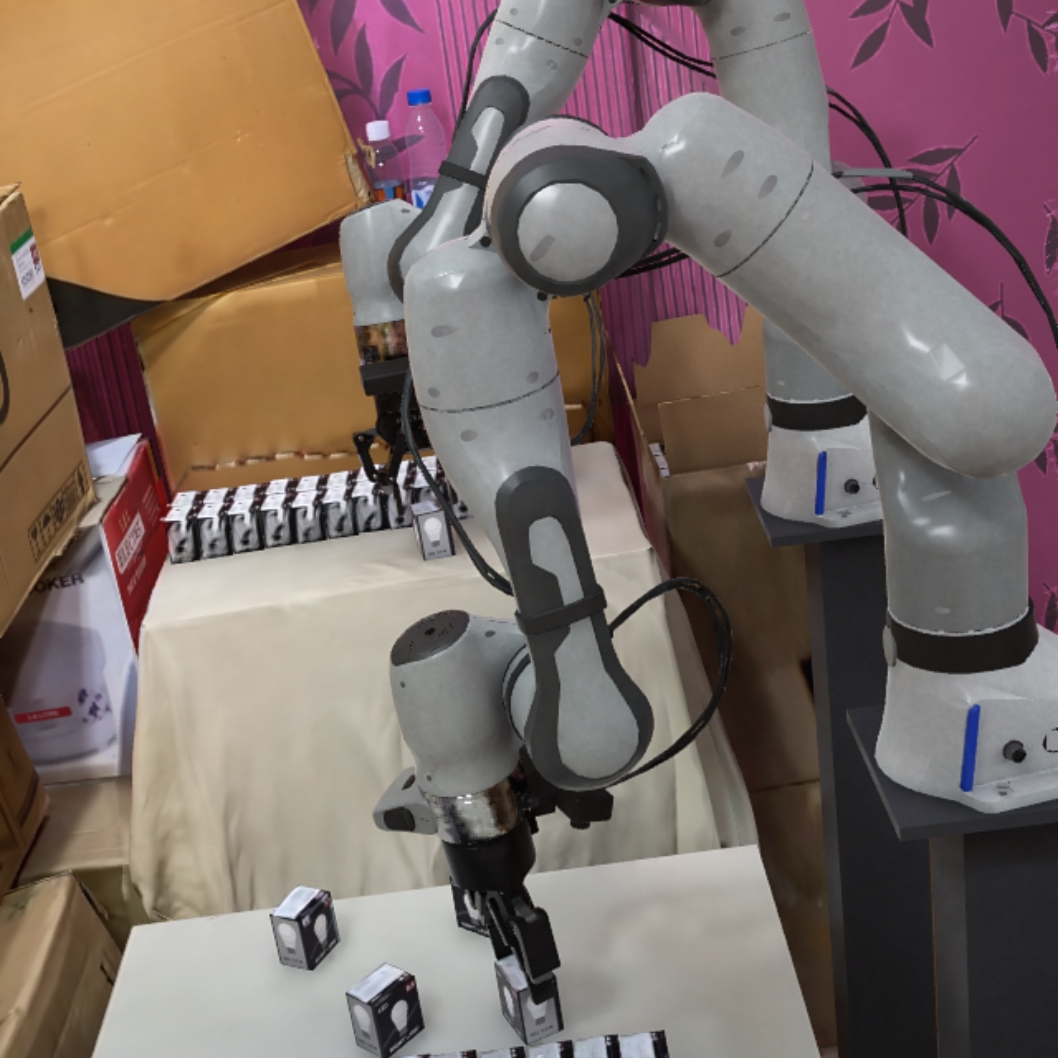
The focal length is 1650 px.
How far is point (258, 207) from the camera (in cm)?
209.7
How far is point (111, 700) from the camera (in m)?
2.032
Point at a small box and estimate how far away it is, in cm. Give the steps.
Pixel: (428, 513)
Edge pixels: (426, 501), (438, 558)
Apparent size = √((438 - 426)² + (558 - 501)²) = 58 px
Real size ≈ 7.0 cm
Distance from the camera = focal length × real size / apparent size = 1650 × 7.0 / 58 = 199.1 cm
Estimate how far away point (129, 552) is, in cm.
204.2
